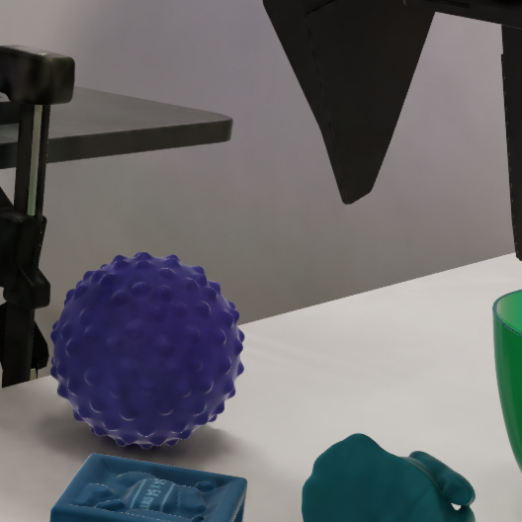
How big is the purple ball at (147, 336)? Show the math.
Actual size ≈ 8.5 cm
Endpoints: (147, 253), (147, 448)
Apparent size = 448 - 253 = 195 px
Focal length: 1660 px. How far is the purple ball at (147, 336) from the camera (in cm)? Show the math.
Depth = focal length × actual size / apparent size = 1660 × 8.5 / 195 = 72.4 cm
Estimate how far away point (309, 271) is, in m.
1.420
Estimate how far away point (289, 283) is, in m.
1.435
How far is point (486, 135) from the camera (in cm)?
129.4
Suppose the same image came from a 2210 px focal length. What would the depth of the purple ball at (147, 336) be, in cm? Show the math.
Depth = focal length × actual size / apparent size = 2210 × 8.5 / 195 = 96.3 cm
